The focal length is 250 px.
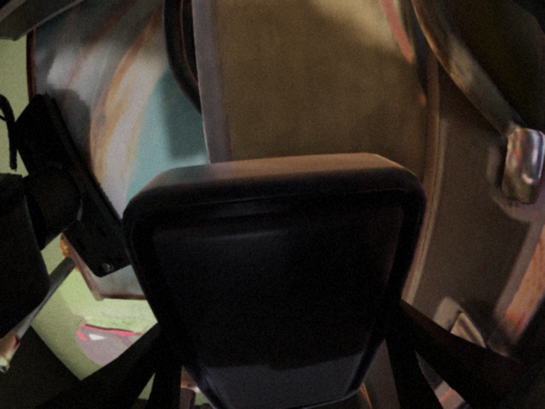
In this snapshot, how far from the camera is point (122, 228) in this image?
0.054m

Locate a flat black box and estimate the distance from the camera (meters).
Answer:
[253,275], 0.062 meters

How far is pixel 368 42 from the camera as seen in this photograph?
0.093 meters

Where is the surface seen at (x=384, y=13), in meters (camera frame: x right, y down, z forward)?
(0.055, -0.093, 0.086)

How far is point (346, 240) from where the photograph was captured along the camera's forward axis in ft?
0.203

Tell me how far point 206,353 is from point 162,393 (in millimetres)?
27

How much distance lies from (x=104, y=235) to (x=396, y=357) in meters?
0.254

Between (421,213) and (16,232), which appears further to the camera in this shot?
(16,232)

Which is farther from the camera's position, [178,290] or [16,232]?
[16,232]

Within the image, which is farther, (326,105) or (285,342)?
(326,105)

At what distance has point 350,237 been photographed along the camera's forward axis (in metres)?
0.062

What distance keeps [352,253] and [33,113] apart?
28.4 cm

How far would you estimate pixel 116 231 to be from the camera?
0.204 m

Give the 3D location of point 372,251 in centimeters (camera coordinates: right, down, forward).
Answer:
(2.8, 1.3, 6.5)

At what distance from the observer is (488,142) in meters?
0.070

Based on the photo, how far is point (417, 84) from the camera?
101 mm

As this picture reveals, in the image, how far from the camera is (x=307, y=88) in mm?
100

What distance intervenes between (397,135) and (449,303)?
0.308 feet
